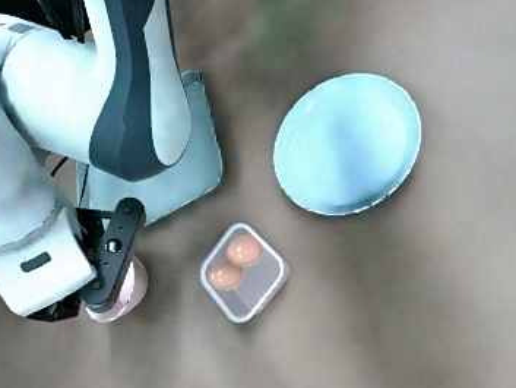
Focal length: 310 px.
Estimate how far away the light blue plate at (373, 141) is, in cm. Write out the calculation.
Physical span ≈ 18.7 cm
Edge pixels: (292, 199), (402, 89)
Span in the image = √((402 - 292)² + (199 - 89)²) = 156 px
Distance = focal length · physical span / span in the image = 310 · 18.7 / 156 = 37.2 cm
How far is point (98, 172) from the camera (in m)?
0.651
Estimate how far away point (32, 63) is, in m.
0.219
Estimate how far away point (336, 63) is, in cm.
45.2
